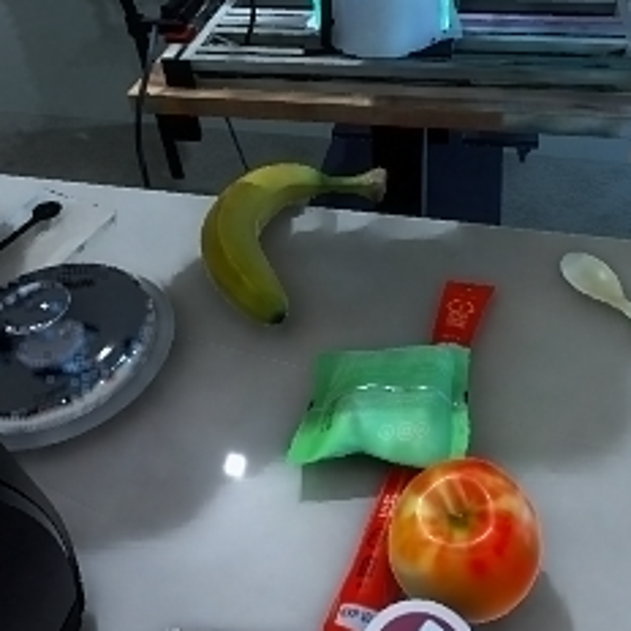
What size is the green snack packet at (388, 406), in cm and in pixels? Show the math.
Actual span ≈ 9.6 cm
Edge pixels: (307, 406), (467, 406)
Apparent span = 467 − 307 = 160 px
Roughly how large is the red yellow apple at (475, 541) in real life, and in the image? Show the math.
Actual span ≈ 6.6 cm
Edge pixels: (394, 506), (538, 568)
Apparent span = √((538 − 394)² + (568 − 506)²) = 157 px
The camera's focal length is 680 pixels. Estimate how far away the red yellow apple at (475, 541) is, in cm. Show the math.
Distance = focal length × actual span ÷ apparent span = 680 × 6.6 ÷ 157 = 28.6 cm
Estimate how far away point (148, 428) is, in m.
0.406
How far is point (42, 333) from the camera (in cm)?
41.7
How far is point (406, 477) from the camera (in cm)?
36.2
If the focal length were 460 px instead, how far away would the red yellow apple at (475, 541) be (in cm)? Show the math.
Distance = focal length × actual span ÷ apparent span = 460 × 6.6 ÷ 157 = 19.3 cm
